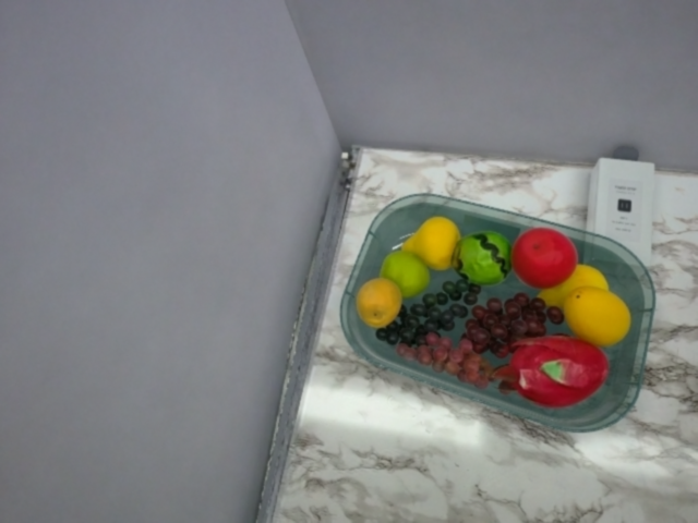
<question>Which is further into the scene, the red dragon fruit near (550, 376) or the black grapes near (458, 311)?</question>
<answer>the black grapes</answer>
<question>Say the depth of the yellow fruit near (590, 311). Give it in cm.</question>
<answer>58.0 centimetres</answer>
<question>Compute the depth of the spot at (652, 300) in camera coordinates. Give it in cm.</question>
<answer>59.1 centimetres</answer>
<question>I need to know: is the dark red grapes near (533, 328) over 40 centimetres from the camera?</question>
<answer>yes</answer>
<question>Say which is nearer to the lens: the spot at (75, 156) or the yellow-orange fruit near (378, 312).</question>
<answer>the spot at (75, 156)</answer>
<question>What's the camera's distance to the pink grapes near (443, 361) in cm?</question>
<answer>63.1 centimetres</answer>
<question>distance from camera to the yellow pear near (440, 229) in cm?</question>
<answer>67.5 centimetres</answer>
